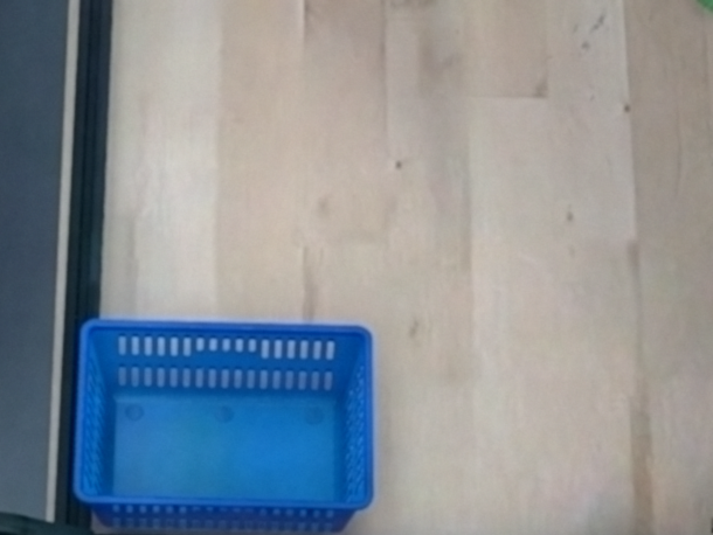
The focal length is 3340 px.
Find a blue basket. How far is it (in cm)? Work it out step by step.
Position in the image: (163, 465)
Opposite edges: (77, 422), (374, 429)
Span in pixels = sqrt((374 - 77)**2 + (429 - 422)**2) = 297 px
Real span ~ 15.6 cm
Depth = focal length * real span / span in pixels = 3340 * 15.6 / 297 = 175.4 cm
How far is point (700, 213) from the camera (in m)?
1.89
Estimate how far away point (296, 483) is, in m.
1.80
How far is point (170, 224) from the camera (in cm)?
188.8
